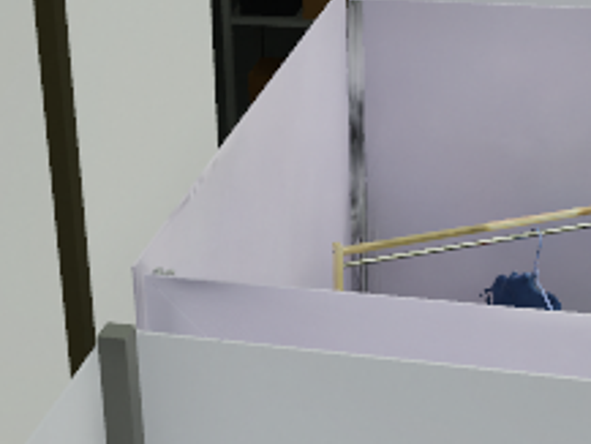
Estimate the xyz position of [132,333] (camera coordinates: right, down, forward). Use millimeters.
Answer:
(-212, 145, 2330)

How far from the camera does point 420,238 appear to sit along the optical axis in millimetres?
3359

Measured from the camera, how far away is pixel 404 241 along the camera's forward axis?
10.990 feet

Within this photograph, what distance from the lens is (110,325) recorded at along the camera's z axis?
2.342 meters

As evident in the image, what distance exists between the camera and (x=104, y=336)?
91.15 inches

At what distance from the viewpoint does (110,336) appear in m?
2.315

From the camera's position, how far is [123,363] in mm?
2324

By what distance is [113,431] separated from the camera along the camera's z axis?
2.375m

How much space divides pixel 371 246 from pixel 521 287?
0.378 metres

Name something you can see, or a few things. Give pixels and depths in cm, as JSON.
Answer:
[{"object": "wooden clothes rack", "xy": [497, 224], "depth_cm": 340.0}]

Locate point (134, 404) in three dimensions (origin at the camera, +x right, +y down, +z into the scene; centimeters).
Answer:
(-21.2, 24.1, 236.4)

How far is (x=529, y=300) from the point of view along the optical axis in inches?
138.71
